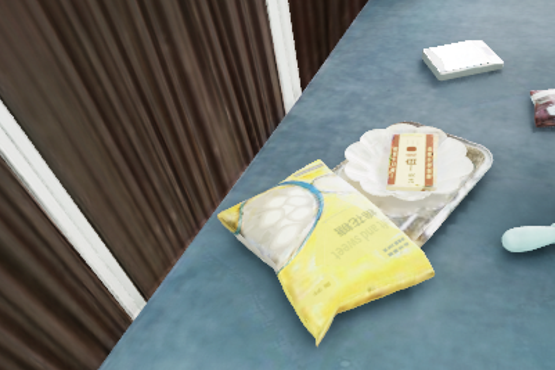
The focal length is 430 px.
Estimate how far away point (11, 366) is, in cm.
67.5
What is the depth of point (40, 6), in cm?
58.6
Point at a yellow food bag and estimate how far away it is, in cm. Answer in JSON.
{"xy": [332, 248], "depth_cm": 49.8}
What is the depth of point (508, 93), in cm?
76.3
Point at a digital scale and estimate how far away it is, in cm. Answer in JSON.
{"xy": [486, 60], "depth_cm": 81.4}
